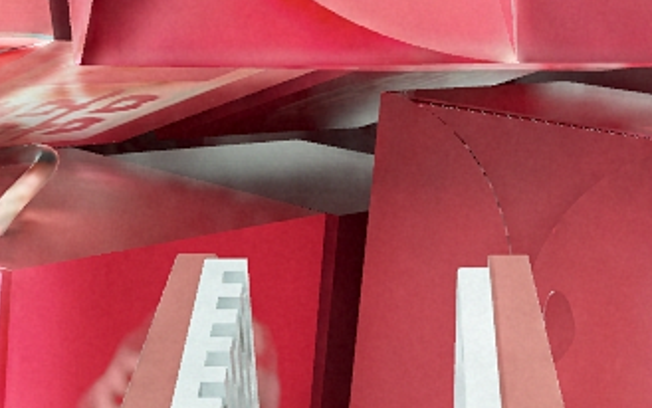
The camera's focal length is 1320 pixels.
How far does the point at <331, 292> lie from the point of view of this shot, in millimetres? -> 310 millimetres.
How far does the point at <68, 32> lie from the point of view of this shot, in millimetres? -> 224 millimetres.
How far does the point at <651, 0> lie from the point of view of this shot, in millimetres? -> 193 millimetres.
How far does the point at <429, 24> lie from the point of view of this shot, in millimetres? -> 169 millimetres.
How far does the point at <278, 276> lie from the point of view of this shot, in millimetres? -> 294 millimetres.
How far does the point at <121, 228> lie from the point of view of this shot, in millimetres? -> 269 millimetres.
